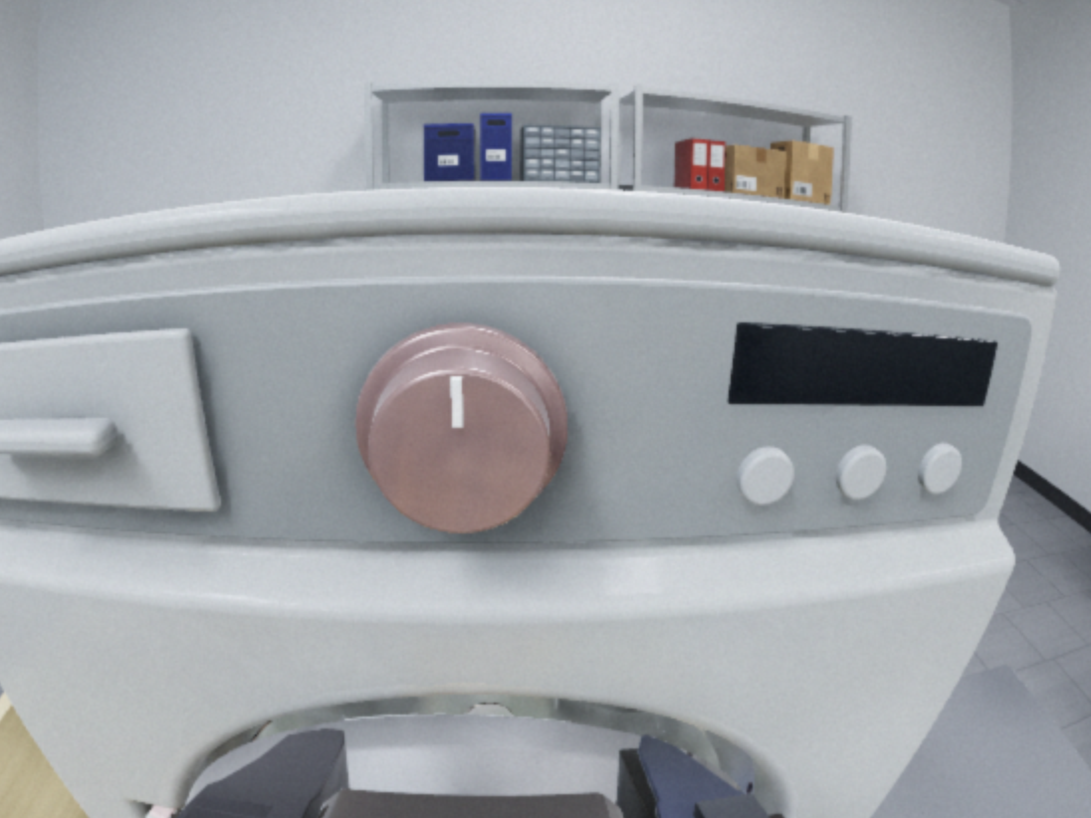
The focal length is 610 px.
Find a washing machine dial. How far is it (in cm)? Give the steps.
Pixel: (442, 405)
Opposite edges: (387, 499), (535, 351)
Span in the image = √((535 − 387)² + (499 − 351)²) = 209 px
Physical span ≈ 4.6 cm
Distance = focal length × physical span / span in the image = 610 × 4.6 / 209 = 13.4 cm
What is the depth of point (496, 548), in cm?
16.2
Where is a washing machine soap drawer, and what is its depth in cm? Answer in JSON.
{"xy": [34, 436], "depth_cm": 12.8}
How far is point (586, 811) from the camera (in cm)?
4.6
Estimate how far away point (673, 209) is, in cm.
12.7
